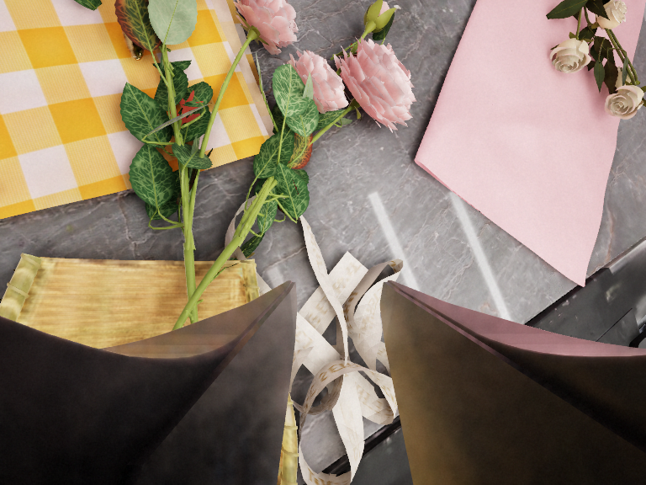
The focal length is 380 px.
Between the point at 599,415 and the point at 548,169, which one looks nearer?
the point at 599,415

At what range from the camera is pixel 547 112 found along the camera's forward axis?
1.474ft

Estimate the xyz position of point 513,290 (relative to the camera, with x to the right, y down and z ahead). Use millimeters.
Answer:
(199, 51, 394)

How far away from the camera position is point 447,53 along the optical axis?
0.403 metres

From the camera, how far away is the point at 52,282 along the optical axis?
0.214 m

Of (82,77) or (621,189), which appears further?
(621,189)

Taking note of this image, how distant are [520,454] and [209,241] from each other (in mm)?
257

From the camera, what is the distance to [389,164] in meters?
0.351

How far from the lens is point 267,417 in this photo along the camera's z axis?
0.067 m

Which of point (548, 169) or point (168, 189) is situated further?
point (548, 169)

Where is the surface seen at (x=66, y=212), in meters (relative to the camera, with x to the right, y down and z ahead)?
(-0.163, -0.019, 0.240)

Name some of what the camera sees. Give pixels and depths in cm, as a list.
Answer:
- white ribbon [331, 291]: 28.9 cm

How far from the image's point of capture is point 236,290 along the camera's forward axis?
0.260 metres

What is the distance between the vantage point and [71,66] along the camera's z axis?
0.814 feet

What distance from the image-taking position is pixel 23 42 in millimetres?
239

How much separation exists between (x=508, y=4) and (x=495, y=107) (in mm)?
137

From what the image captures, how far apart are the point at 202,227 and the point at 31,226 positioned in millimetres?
101

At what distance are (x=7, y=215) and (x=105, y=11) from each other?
15.5 centimetres
